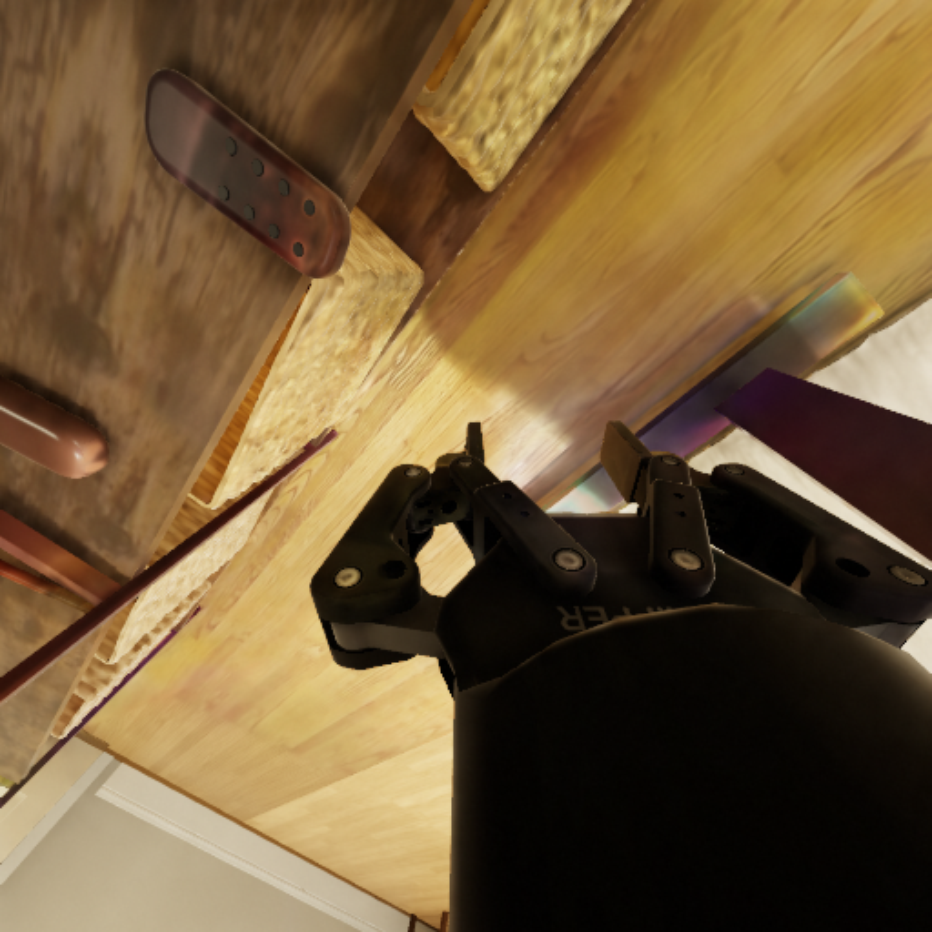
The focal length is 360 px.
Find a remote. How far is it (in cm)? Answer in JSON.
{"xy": [235, 170], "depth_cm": 18.0}
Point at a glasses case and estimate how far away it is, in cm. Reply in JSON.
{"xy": [22, 430], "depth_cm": 27.3}
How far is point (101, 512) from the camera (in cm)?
34.5
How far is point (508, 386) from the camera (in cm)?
68.1
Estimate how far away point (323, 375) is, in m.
0.434
